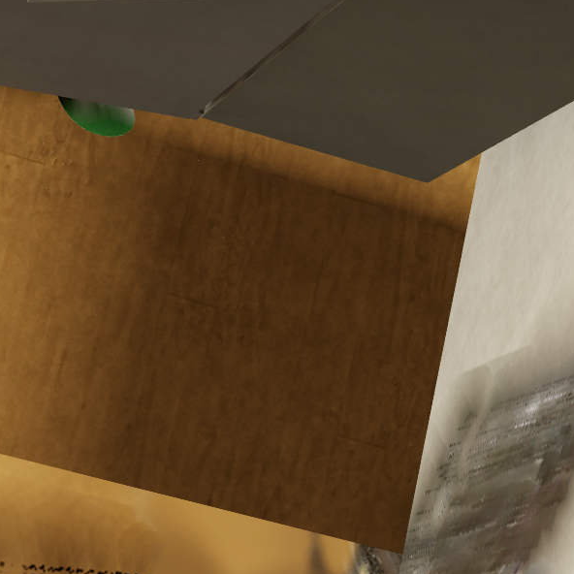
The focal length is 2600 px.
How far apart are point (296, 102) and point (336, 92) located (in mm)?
128

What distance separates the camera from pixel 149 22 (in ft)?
14.101

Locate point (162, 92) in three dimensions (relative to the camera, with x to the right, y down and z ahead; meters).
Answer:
(-0.226, -0.353, 4.715)

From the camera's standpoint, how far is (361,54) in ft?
14.413

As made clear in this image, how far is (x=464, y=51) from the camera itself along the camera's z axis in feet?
14.013

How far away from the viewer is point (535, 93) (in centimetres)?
440.5

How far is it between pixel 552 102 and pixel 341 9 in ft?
1.498

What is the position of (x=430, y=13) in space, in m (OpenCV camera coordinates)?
(0.229, -0.435, 4.124)

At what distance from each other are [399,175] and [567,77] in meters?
0.809

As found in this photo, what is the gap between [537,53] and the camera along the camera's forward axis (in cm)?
420.8

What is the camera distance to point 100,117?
190.96 inches

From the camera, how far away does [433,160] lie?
490.8 cm

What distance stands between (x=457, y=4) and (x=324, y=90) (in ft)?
1.993

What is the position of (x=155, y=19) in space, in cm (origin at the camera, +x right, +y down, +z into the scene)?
(-21.6, -44.0, 427.9)

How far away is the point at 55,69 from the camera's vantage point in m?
4.632

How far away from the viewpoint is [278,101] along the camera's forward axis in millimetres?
4744
